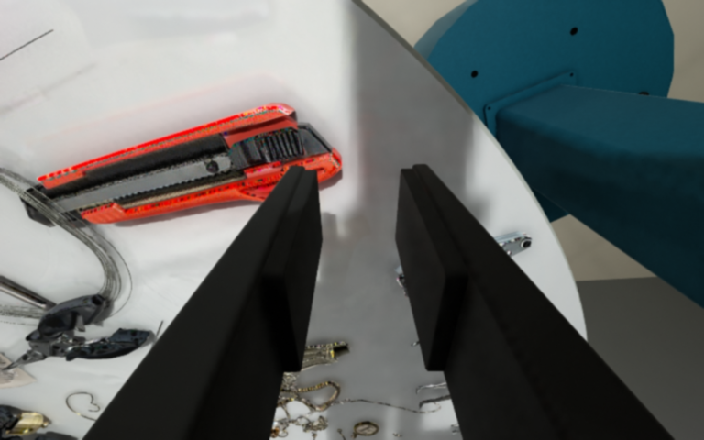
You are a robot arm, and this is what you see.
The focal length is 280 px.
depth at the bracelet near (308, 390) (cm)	23
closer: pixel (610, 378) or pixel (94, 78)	pixel (610, 378)
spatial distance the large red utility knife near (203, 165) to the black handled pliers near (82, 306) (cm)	13
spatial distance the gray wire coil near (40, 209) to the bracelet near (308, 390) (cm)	21
